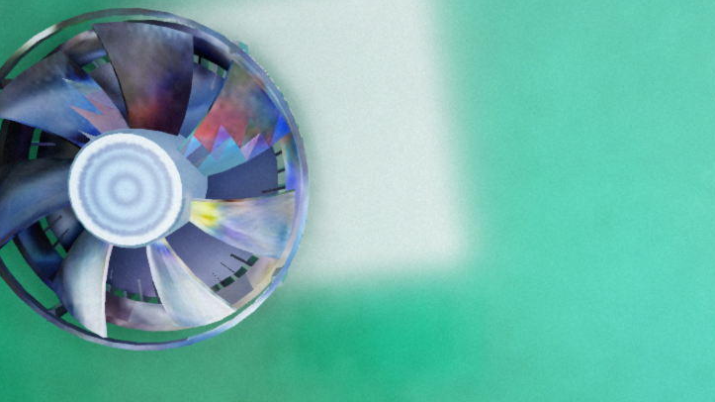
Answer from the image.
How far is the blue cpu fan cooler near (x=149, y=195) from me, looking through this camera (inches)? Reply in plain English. Close to 8.6 inches.
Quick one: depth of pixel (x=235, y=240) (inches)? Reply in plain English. I'd estimate 9.5 inches.
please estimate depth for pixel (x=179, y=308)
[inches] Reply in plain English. 9.5 inches from the camera.
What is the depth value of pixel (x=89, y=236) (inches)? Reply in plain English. The camera is 9.4 inches from pixel (x=89, y=236).
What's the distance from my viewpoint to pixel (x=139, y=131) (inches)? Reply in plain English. 8.6 inches, roughly.
